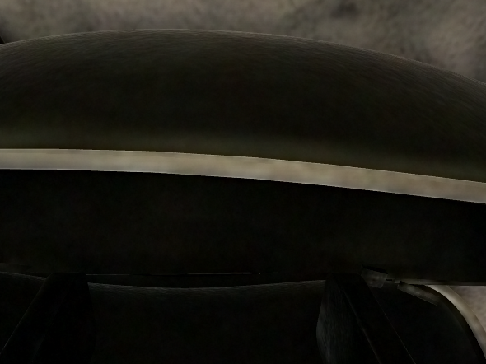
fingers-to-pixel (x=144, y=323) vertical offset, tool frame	0.03 m down
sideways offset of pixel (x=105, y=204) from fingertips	0.03 m to the left
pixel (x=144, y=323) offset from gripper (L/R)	0.02 m to the left
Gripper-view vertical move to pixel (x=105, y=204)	up
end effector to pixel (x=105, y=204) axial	0.02 m
